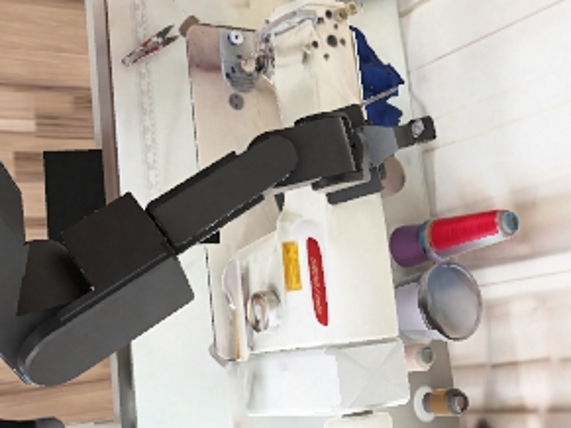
From where this photo was taken, how far away is the white sewing machine handwheel at pixel (369, 423)?
Answer:
1.066 meters
Does the red purple thread cone at pixel (399, 246) sit beyond the 2.1 meters mark from the camera?
Answer:
no
Guess how far the sewing machine lever at pixel (240, 334) is from the lens.
Answer:
1.174 meters
The plastic tub at pixel (428, 313) vs pixel (356, 275), which is nearer the lens?
Answer:
pixel (356, 275)
Tell me the distance from the camera to the brown thread spool at pixel (438, 397).
Answer:
1.352 meters
For the log: distance between the brown thread spool at pixel (438, 397) and pixel (154, 189)?
Answer:
0.529 meters
